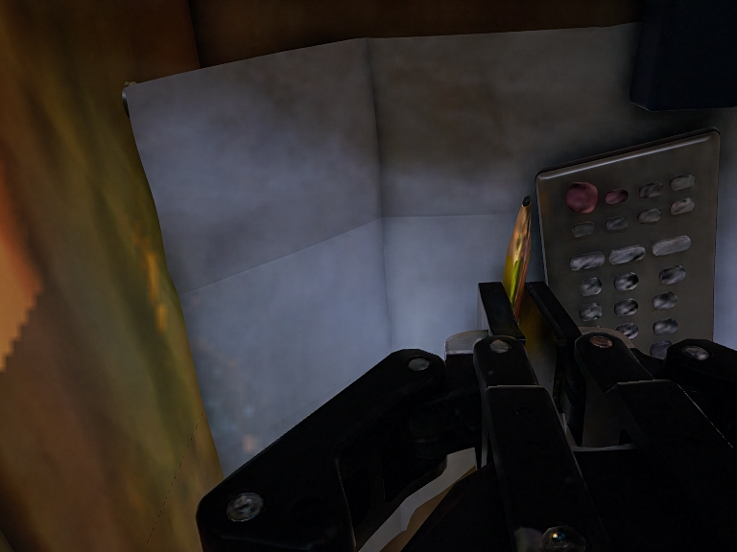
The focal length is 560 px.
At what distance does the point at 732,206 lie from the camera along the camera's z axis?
0.173 m

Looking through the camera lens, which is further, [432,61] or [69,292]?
[432,61]

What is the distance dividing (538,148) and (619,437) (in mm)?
94

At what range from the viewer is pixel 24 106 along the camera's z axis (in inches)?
3.53

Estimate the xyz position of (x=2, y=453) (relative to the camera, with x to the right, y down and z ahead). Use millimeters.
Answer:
(-52, 26, 84)

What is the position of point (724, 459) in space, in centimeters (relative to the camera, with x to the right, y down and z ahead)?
(5.3, 2.7, 8.1)

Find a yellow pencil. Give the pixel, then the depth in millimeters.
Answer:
(513, 287), 156 millimeters

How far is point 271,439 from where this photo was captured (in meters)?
0.181

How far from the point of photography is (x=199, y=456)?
0.527 ft

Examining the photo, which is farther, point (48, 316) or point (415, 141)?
point (415, 141)

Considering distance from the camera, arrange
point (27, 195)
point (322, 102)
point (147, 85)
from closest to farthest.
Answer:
point (27, 195) → point (147, 85) → point (322, 102)

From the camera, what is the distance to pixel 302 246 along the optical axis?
16.5 centimetres

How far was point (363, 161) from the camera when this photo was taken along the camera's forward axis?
16.5 centimetres

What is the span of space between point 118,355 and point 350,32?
0.338 ft

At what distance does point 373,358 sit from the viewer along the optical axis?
0.202m

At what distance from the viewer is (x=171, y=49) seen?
14.4 cm

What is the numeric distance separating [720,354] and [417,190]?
9.5 centimetres

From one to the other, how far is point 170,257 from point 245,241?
20 millimetres
